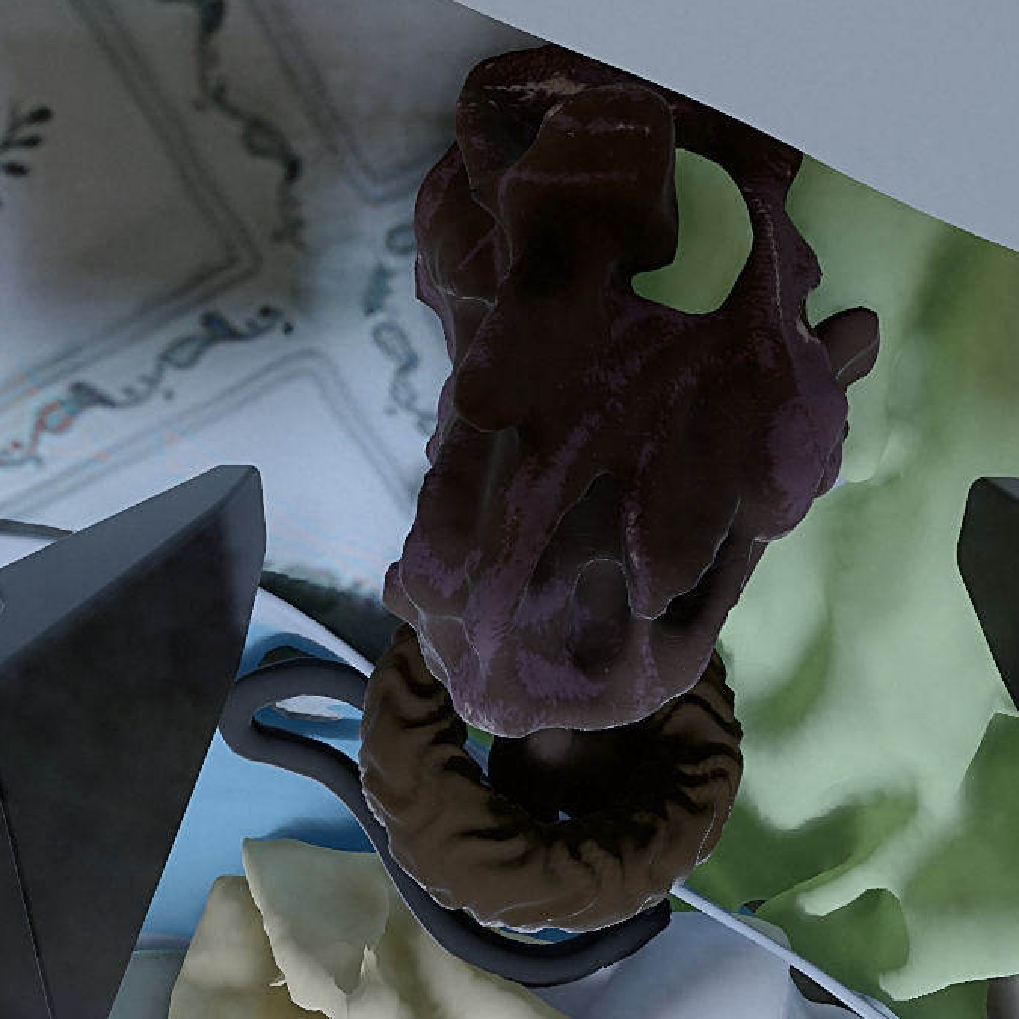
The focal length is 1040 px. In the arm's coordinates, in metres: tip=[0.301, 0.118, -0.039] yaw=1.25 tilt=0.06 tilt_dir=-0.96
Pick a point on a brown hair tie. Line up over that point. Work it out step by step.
Brown hair tie: pixel (648, 835)
Going straight down, the gripper lands at: (593, 372)
Offset right in the image ≈ 0.008 m
Offset up in the image ≈ -0.052 m
Image right, in the arm's axes = (cos(yaw), sin(yaw)) = (cos(1.25), sin(1.25)) = (0.315, 0.949)
Image up, in the arm's axes = (-sin(yaw), cos(yaw)) = (-0.949, 0.315)
Move = offset right · image right + offset up · image up = 0.008 · (0.315, 0.949) + (-0.052) · (-0.949, 0.315) = (0.052, -0.009) m
Target = tip + move = (0.301, 0.118) + (0.052, -0.009) = (0.353, 0.109) m
Distance to move = √(0.052² + (-0.009)²) = 0.053 m
Already lined up (within 0.02 m)? 0.053 ≥ 0.02, so no
